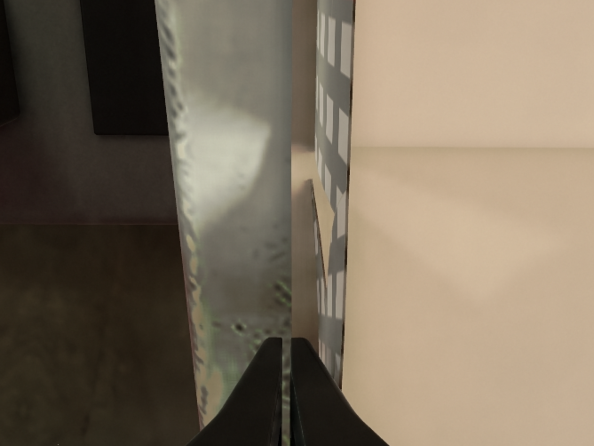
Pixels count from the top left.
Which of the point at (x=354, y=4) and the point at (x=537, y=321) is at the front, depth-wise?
point at (x=354, y=4)
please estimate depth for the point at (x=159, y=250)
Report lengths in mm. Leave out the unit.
1087
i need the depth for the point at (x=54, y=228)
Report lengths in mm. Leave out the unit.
1067
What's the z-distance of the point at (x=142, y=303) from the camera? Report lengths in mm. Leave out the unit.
1122
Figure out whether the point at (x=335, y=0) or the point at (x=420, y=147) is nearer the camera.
point at (x=335, y=0)
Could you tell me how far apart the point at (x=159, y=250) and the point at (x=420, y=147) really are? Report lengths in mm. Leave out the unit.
974
